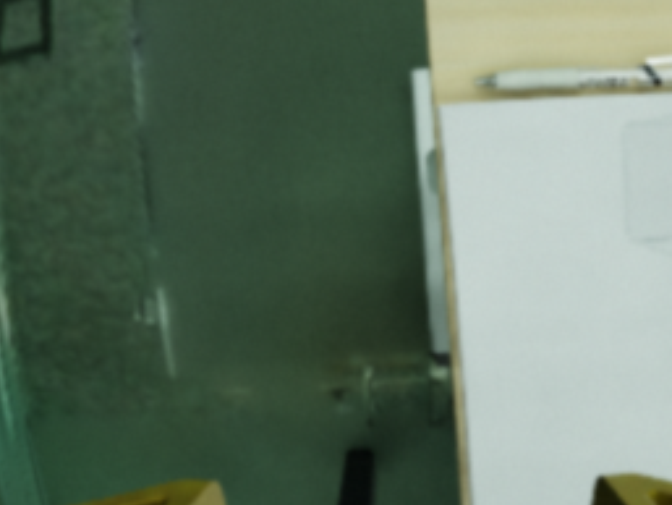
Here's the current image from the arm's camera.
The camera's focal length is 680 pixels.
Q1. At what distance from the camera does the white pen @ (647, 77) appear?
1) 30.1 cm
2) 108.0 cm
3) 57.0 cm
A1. 1

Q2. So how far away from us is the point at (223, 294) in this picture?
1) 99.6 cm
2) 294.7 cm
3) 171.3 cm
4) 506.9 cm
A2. 1

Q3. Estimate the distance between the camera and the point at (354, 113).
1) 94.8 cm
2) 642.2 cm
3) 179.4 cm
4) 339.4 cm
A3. 1

